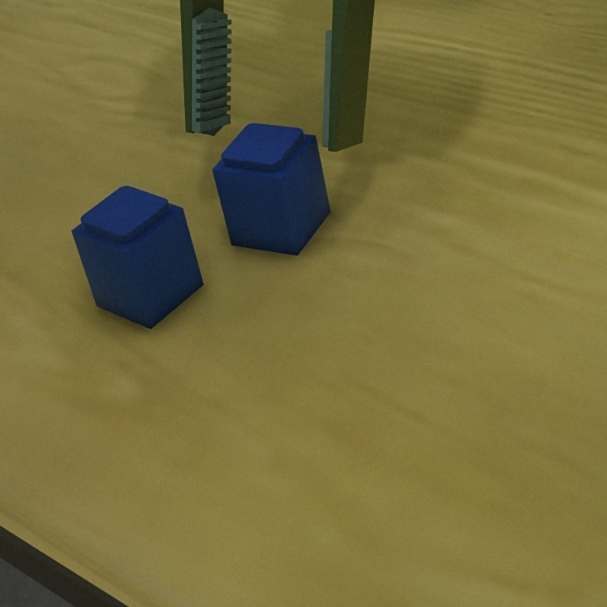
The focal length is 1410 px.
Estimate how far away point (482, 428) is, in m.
0.48
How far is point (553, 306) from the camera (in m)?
0.53
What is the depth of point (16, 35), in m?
0.80
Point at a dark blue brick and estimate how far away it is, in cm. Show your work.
Position in the image: (276, 203)
Endpoints: (258, 123), (284, 253)
Apparent size = √((284 − 258)² + (253 − 123)²) = 133 px
True size ≈ 5.5 cm
Depth = focal length × true size / apparent size = 1410 × 5.5 / 133 = 58.3 cm
